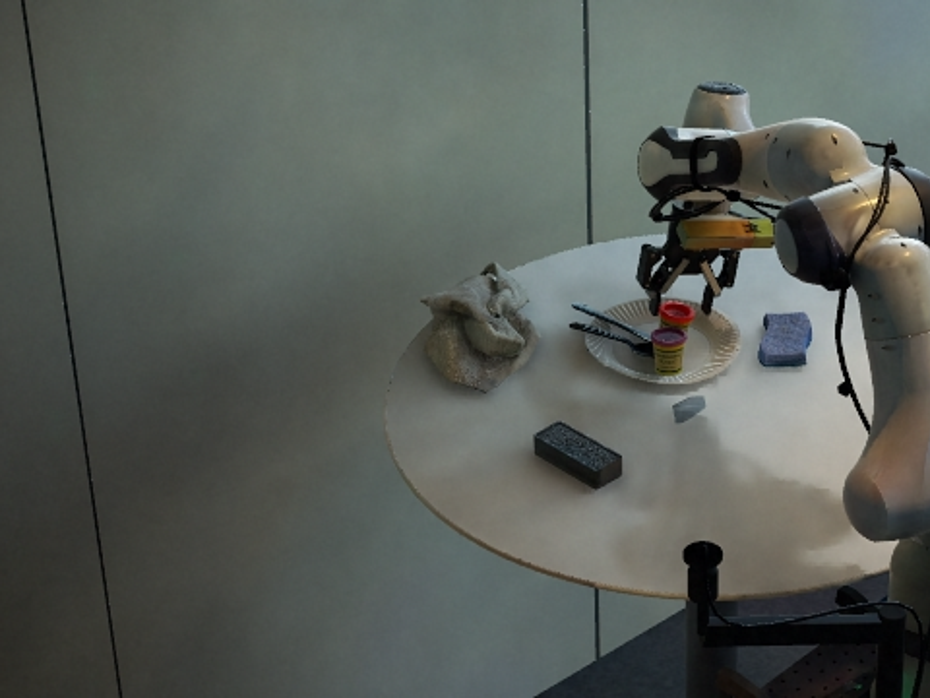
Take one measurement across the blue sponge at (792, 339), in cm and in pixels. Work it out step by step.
Real span ≈ 7.0 cm
Endpoints: (763, 339), (811, 339)
Apparent span = 811 - 763 = 48 px
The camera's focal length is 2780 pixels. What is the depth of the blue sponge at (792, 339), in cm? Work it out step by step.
Depth = focal length * real span / apparent span = 2780 * 7.0 / 48 = 405.4 cm
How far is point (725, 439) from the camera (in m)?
3.79
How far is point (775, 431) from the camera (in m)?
3.81
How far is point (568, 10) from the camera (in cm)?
437.7
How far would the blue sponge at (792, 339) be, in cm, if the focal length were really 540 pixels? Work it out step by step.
Depth = focal length * real span / apparent span = 540 * 7.0 / 48 = 78.8 cm
